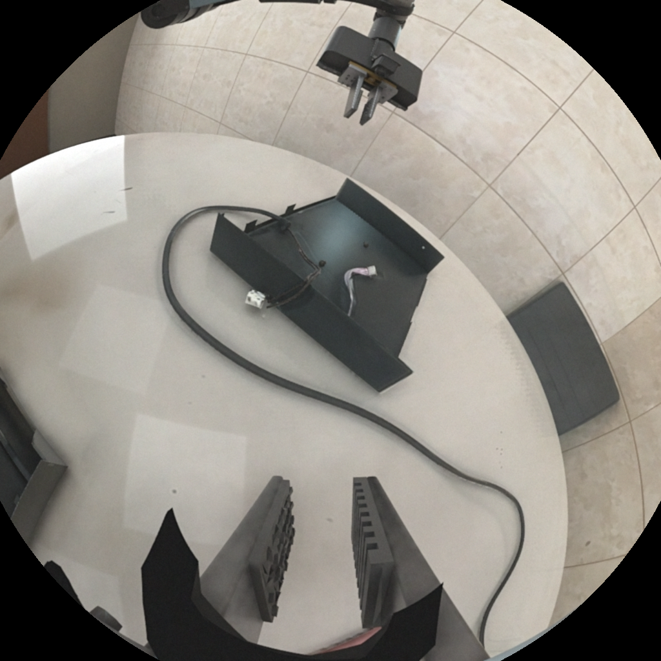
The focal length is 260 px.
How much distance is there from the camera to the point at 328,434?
0.153m

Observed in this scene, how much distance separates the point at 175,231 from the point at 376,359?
0.187 meters

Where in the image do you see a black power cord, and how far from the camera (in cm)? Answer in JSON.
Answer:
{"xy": [421, 449], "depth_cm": 17.3}

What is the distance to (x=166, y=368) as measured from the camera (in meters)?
0.126

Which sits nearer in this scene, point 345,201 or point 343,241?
point 343,241

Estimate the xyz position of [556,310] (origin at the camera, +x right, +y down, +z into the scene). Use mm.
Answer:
(692, -60, 566)

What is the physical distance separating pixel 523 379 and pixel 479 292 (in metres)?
0.182

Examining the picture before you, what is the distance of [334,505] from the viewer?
0.421 feet

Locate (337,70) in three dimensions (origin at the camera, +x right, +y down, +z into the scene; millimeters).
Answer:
(10, -339, 210)

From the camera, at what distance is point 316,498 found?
12.6cm

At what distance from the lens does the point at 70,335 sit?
99mm

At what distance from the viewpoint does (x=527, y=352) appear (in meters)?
0.606

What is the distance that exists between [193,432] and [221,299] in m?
0.093

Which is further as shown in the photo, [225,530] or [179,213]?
[179,213]

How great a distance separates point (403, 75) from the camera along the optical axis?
21.5 centimetres

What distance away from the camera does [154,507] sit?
84 mm

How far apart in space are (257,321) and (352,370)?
7.7cm

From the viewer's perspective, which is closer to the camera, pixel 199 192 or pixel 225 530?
pixel 225 530
